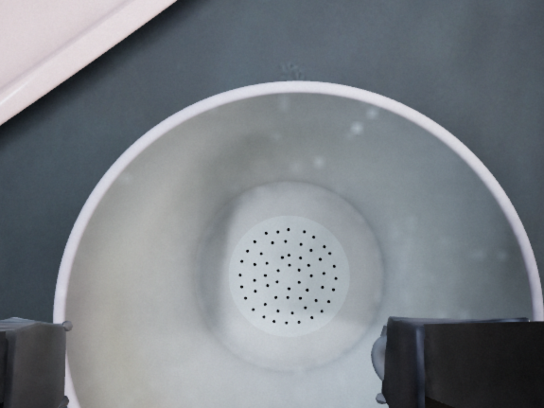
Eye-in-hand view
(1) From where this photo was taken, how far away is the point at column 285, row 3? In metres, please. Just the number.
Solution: 0.286
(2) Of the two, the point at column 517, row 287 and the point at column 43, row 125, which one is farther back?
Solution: point at column 43, row 125
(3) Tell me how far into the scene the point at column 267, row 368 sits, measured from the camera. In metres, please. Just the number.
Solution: 0.282
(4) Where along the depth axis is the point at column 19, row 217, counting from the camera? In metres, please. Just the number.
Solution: 0.288
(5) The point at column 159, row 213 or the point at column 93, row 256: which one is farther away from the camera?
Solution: point at column 159, row 213
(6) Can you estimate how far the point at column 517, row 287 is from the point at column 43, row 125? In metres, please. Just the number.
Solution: 0.193
